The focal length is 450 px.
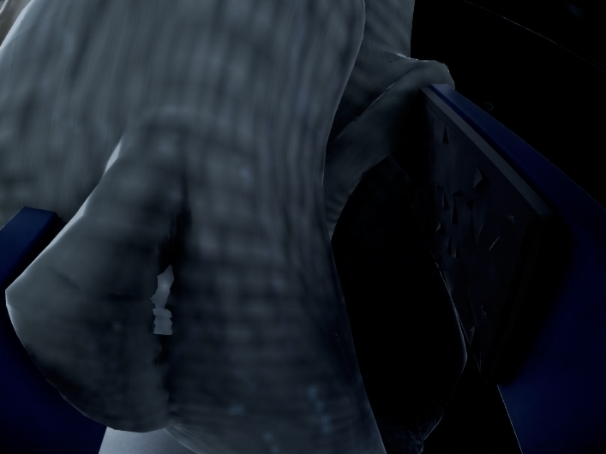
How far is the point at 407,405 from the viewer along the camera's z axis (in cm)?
10.5

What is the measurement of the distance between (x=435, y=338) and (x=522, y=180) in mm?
65

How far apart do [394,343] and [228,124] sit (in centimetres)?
8.0

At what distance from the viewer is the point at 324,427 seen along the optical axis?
0.052 metres

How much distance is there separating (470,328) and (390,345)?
4.8cm

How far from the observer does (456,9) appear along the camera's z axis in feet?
1.447

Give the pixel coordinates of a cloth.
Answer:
(178, 131)

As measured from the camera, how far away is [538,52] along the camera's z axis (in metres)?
0.438

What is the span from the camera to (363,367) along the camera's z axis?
10.5 cm

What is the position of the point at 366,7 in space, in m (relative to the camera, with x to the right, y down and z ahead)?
(0.013, -0.044, 0.082)

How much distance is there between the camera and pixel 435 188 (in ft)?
0.240

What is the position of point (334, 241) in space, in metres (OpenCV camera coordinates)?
(0.008, 0.004, 0.109)

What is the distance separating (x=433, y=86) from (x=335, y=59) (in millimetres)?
34

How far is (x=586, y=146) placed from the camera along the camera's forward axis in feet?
1.418

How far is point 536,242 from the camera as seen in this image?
0.134 ft

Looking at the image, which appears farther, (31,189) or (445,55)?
(445,55)

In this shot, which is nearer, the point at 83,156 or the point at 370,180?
the point at 83,156
